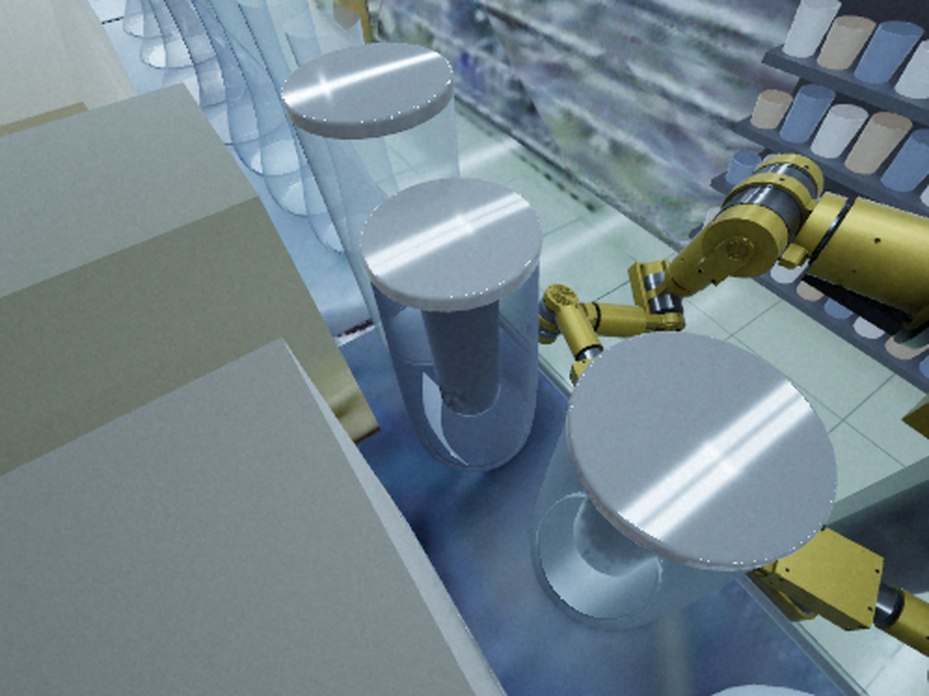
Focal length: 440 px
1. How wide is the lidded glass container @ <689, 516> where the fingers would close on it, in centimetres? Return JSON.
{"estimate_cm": 9.3}
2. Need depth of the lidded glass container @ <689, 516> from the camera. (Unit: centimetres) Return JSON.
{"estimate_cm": 14.0}
